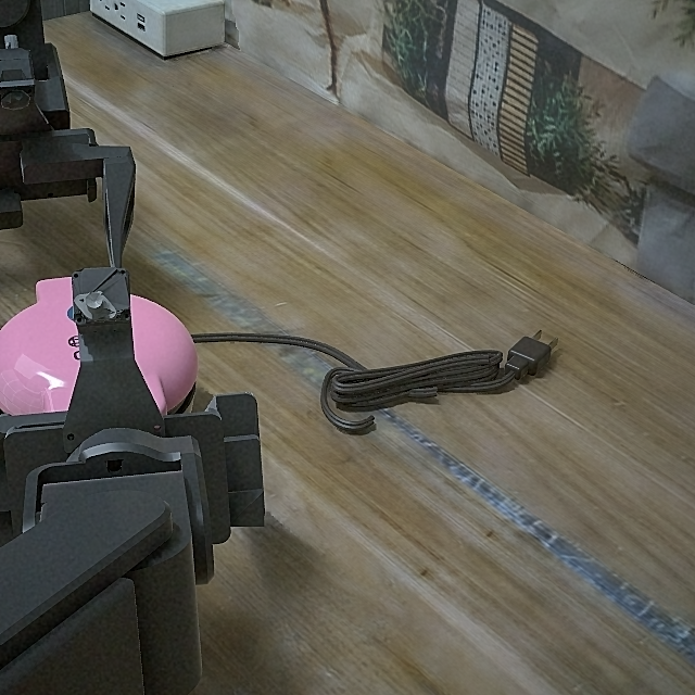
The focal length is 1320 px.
From the camera, how far is pixel (220, 99) (m)? Tell me briefly.
1.194 m, roughly.
What depth does the camera see pixel (348, 305) at (m)? Tell me briefly.
It's about 0.925 m away.
How far is pixel (289, 75) from pixel (220, 99) (m)? Tell me briefly.
Estimated: 0.089 m.
the depth at pixel (23, 482) (m)? Tell me briefly.
Looks like 0.619 m.
